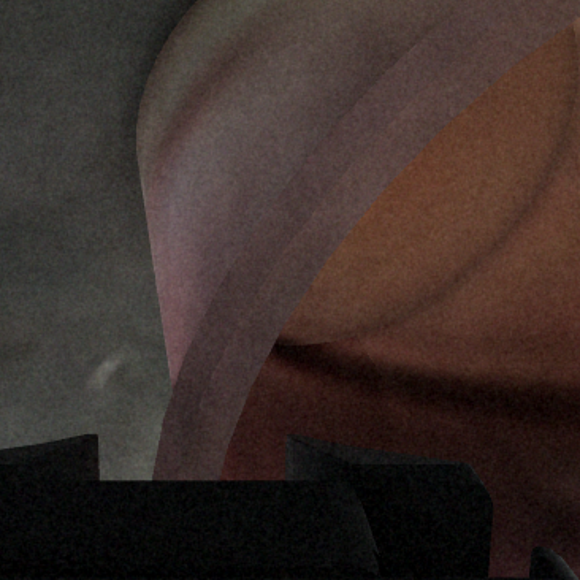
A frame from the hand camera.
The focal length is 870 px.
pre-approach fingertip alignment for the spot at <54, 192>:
left by 5.7 centimetres, up by 4.0 centimetres
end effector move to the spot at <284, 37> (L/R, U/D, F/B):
right by 2.4 centimetres, up by 9.8 centimetres, forward by 4.9 centimetres
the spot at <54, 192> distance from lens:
34.6 centimetres
